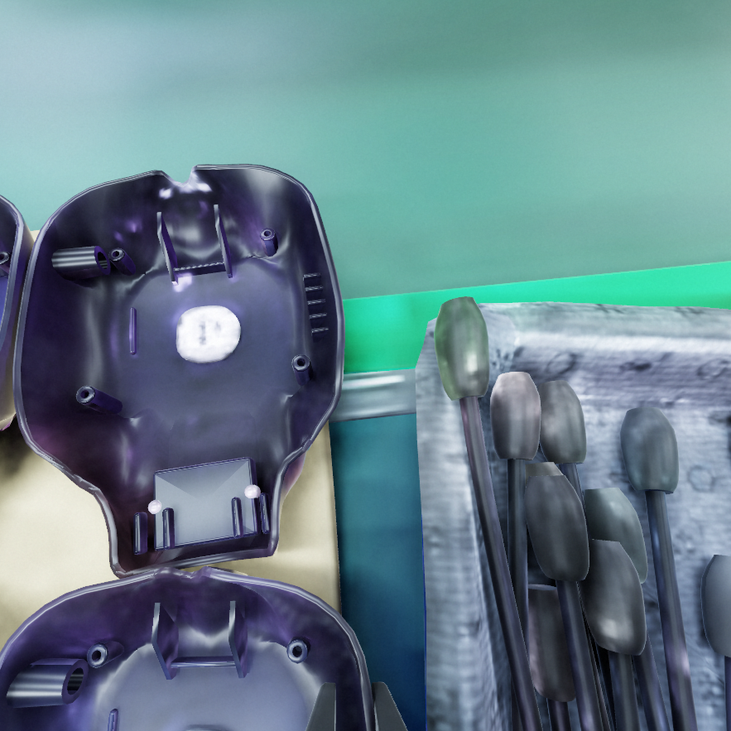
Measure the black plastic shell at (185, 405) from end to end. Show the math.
Real size ≈ 12.8 cm
Opposite edges: (151, 170), (209, 563)
Size in the image = √((209 − 151)² + (563 − 170)²) = 397 px
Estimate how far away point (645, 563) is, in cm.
10.8
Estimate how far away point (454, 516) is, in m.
0.100
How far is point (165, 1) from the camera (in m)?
0.253
